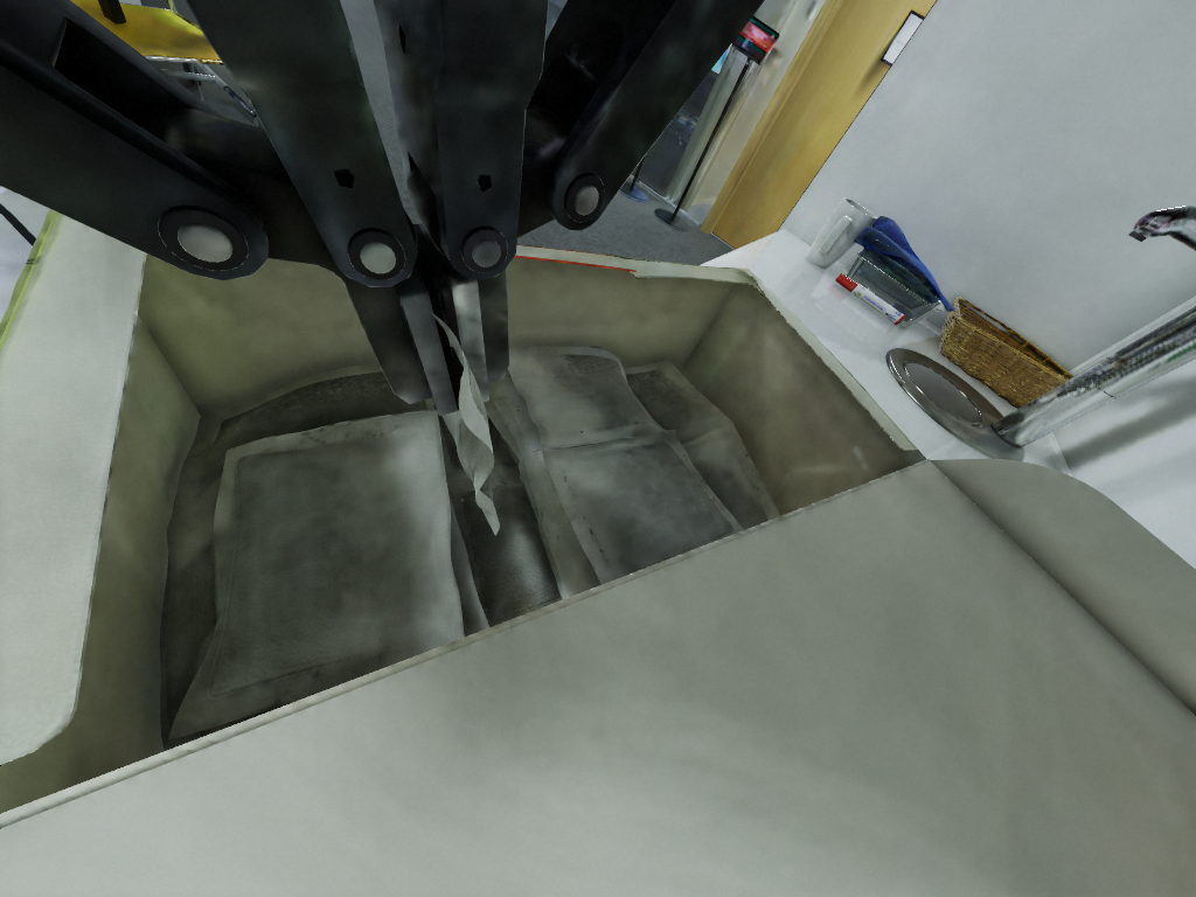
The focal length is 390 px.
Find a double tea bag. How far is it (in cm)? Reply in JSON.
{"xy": [659, 510], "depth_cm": 15.9}
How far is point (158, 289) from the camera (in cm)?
11.5
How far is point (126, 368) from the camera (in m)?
0.066
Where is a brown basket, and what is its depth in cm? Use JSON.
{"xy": [988, 342], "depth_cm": 62.9}
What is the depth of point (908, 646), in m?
0.097
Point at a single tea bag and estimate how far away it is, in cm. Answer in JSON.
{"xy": [317, 537], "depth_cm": 10.9}
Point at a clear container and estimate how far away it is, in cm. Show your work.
Position in the image: (856, 271)
Edges: (848, 272), (927, 316)
Apparent size = sqrt((927 - 848)^2 + (316 - 272)^2) = 90 px
Physical size ≈ 15.3 cm
Depth = focal length * physical size / apparent size = 390 * 15.3 / 90 = 66.3 cm
